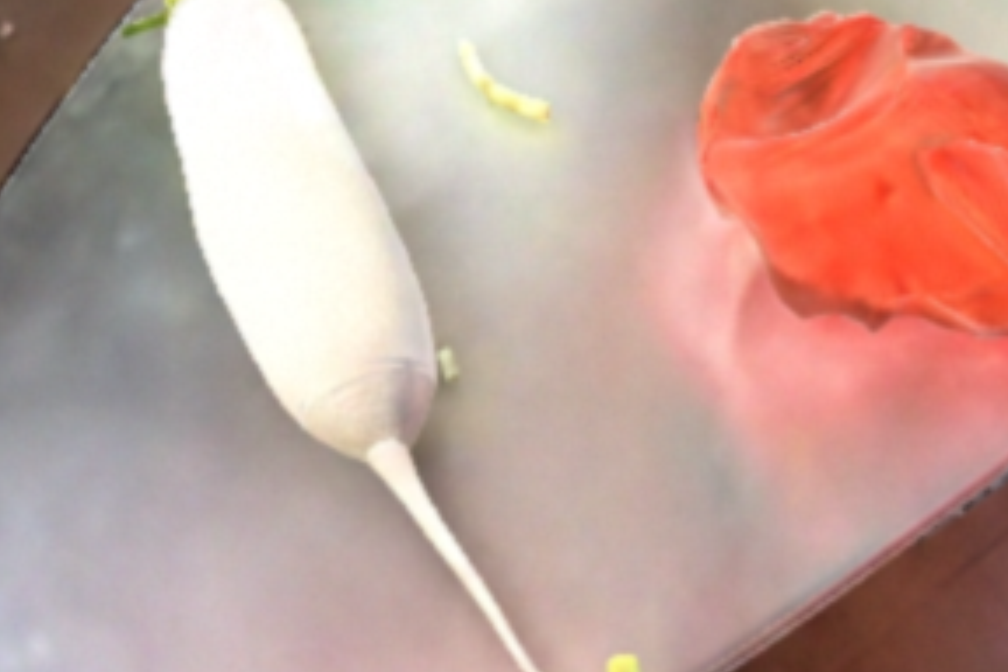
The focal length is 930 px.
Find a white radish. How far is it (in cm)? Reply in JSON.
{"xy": [281, 225], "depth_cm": 27.0}
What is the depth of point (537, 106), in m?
0.368
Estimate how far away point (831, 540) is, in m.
0.301
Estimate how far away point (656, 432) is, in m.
0.318
